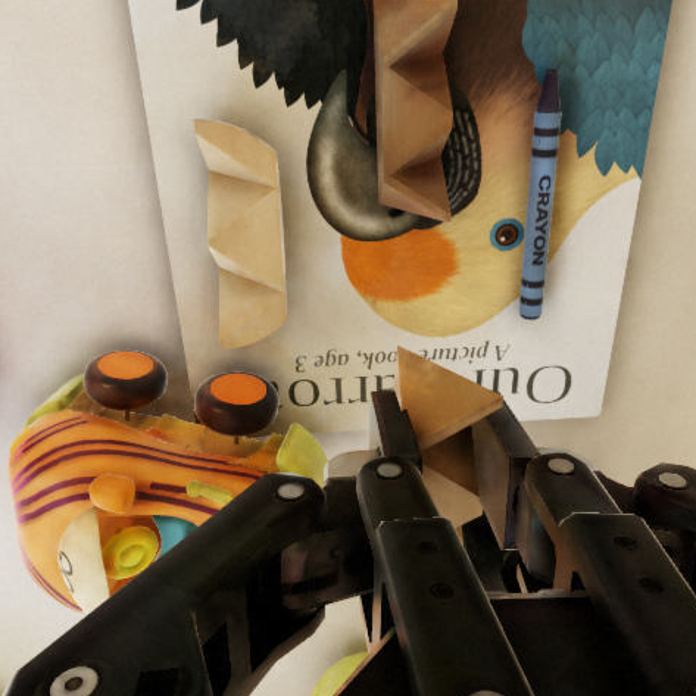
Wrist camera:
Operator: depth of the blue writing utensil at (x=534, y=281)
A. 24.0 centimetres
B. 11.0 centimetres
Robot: A.
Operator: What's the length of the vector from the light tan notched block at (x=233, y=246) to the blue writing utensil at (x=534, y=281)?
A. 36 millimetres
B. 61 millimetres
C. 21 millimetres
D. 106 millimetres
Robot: D.
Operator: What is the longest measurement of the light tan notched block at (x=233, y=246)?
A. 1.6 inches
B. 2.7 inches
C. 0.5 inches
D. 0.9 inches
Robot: B.
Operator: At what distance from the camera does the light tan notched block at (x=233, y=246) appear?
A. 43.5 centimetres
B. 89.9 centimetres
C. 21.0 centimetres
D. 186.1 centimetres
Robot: C.
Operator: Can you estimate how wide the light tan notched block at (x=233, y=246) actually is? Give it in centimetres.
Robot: 2.3 centimetres.
